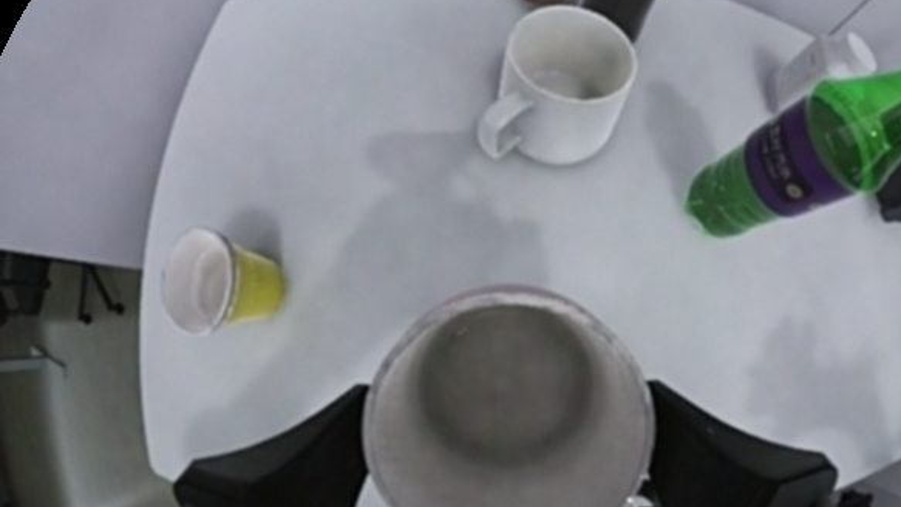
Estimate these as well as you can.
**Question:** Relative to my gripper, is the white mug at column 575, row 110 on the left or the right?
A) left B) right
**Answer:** B) right

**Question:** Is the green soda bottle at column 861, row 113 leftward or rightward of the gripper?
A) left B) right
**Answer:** B) right

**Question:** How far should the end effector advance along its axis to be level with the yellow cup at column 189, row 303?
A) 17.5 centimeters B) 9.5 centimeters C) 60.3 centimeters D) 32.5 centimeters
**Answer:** B) 9.5 centimeters

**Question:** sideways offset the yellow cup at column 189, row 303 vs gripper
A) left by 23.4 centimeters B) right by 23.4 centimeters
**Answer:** A) left by 23.4 centimeters

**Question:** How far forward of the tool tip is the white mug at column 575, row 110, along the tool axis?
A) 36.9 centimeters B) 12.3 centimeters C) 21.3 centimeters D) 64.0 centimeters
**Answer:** B) 12.3 centimeters

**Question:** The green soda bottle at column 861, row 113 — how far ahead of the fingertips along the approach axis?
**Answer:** 1.2 centimeters.

